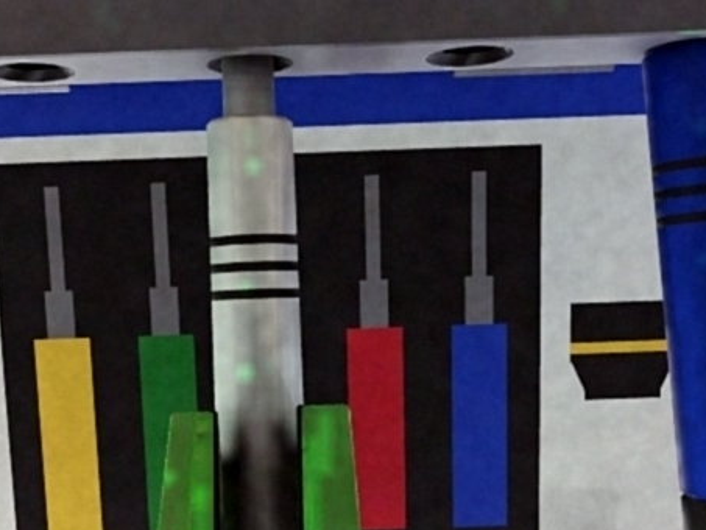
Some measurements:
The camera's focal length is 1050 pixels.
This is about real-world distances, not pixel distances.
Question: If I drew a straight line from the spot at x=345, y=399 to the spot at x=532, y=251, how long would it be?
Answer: 0.077 m

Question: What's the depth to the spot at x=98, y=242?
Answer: 0.331 m

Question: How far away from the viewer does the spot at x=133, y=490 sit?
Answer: 0.348 m

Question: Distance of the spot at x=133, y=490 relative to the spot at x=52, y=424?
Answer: 0.035 m

